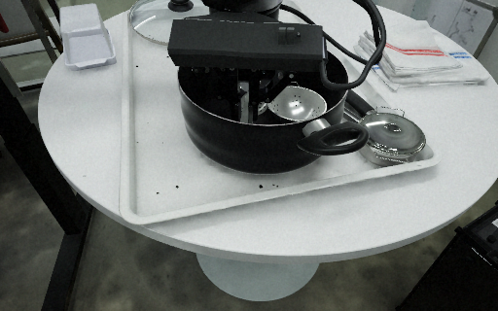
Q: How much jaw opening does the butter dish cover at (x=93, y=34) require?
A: Just about 84 mm.
